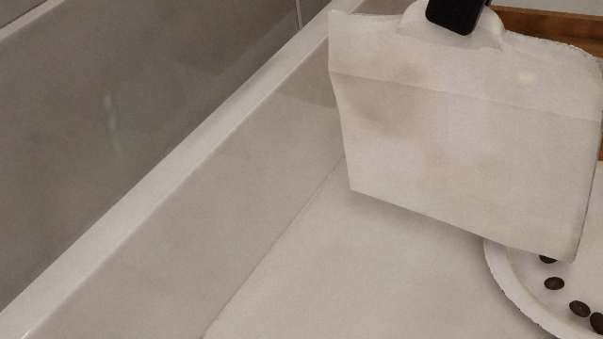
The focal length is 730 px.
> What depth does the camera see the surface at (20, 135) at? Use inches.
11
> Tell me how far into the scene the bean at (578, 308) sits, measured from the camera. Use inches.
15
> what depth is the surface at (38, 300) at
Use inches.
12
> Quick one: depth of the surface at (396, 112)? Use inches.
15
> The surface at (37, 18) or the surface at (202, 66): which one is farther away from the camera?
surface at (202, 66)
